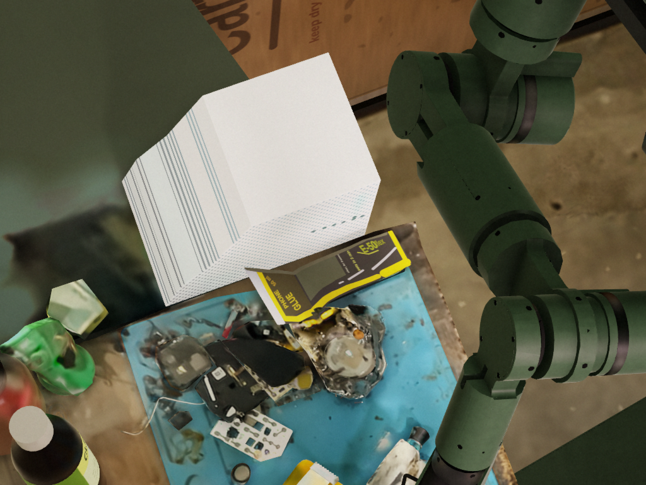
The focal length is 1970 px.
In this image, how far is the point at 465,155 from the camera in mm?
1414

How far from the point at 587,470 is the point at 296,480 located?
681 millimetres

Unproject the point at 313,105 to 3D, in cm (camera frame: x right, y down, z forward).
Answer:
(-0.7, -11.2, 161.3)

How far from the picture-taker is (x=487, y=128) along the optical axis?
1518 mm

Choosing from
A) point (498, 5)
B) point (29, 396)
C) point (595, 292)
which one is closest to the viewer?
point (595, 292)

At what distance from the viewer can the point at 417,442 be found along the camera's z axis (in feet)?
5.23

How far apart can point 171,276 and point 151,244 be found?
42mm

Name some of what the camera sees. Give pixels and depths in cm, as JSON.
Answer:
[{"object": "yellow black glue pack", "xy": [383, 264], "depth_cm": 164.7}, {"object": "white keypad membrane", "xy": [264, 443], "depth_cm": 160.6}, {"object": "black sheet", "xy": [270, 369], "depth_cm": 162.7}, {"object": "translucent rounded square", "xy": [190, 355], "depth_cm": 163.9}, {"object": "white box", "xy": [249, 206], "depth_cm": 157.6}]

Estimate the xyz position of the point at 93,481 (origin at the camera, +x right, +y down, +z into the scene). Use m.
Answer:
(-0.181, 0.188, 1.555)

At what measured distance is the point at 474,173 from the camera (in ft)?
4.58

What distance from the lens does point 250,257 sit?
5.353 feet

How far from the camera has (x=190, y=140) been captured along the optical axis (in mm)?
1635

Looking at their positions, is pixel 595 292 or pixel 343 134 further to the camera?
pixel 343 134

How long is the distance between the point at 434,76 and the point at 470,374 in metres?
0.28

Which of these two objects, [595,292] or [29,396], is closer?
[595,292]

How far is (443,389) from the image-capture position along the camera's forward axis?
63.94 inches

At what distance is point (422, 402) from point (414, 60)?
294 mm

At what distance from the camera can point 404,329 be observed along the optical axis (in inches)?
64.83
